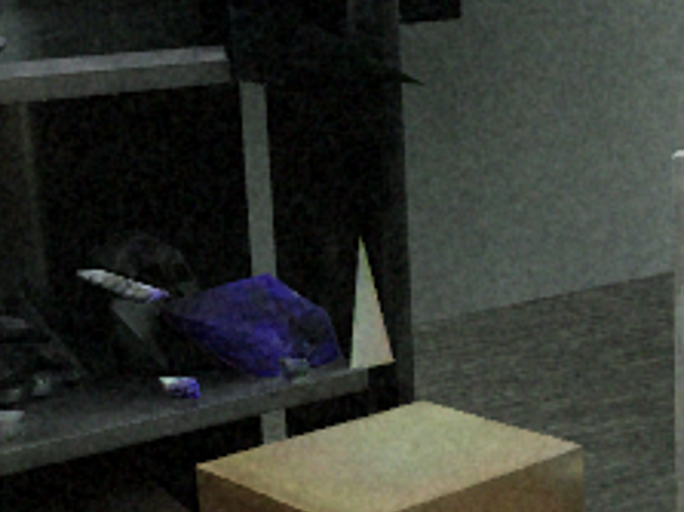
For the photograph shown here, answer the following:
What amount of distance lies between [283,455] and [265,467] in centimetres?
3.7

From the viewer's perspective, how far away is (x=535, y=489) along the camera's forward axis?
128.1 cm

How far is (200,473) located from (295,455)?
0.335 ft

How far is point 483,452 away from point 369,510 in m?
0.180

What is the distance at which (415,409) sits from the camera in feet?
4.744

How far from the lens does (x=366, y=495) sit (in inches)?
47.81

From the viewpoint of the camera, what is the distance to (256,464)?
1301mm

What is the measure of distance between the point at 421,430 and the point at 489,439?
0.252ft

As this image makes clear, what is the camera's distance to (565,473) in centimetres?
130.5

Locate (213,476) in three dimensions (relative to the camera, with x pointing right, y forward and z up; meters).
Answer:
(-0.133, 1.285, -0.228)

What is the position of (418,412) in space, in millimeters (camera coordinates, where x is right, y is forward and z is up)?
(86, 1436, -178)

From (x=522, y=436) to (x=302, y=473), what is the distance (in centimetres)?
24.4

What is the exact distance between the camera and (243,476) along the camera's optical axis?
1.271m

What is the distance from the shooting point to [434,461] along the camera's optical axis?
129.1 cm

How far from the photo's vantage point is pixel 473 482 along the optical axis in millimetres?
1234

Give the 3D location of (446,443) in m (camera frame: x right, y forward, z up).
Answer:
(0.109, 1.340, -0.198)

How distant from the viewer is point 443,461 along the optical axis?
4.233 ft

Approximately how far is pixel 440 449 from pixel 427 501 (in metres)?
0.132
